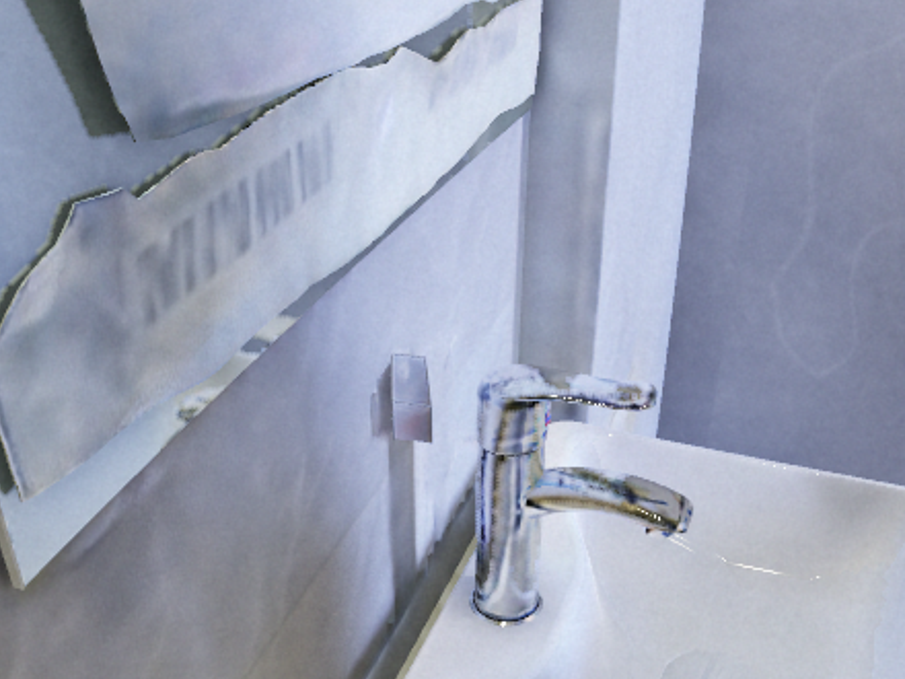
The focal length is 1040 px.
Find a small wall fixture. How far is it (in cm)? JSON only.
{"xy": [406, 369], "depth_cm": 62.5}
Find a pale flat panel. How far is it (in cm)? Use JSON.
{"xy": [83, 332], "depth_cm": 31.9}
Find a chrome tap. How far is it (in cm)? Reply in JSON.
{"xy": [513, 402], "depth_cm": 61.5}
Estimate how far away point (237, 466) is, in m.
0.461
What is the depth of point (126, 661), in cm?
39.2
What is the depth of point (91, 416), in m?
0.328
